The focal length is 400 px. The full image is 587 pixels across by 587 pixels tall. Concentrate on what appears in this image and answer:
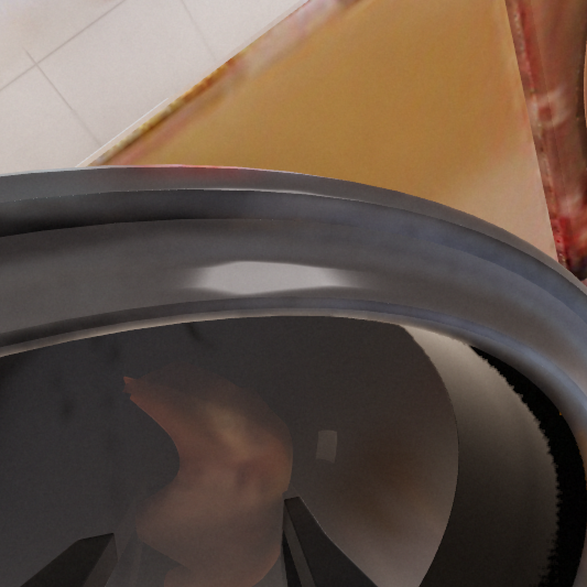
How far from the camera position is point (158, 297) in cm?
3.7

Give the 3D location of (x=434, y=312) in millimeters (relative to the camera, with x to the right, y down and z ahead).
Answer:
(17, 2, 55)

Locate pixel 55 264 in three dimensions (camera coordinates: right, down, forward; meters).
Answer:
(-0.022, -0.003, 0.032)

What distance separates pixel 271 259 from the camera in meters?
0.042

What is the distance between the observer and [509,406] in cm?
11.0

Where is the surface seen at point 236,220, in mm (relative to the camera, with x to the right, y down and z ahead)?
(-6, -7, 38)

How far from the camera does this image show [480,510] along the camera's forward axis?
0.493 feet

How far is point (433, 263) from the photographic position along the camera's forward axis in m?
0.054

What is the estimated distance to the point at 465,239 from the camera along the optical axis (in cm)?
5.2

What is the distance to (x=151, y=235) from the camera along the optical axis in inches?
1.38

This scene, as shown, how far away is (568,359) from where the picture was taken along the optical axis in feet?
0.250

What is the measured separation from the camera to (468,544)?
15.8 centimetres
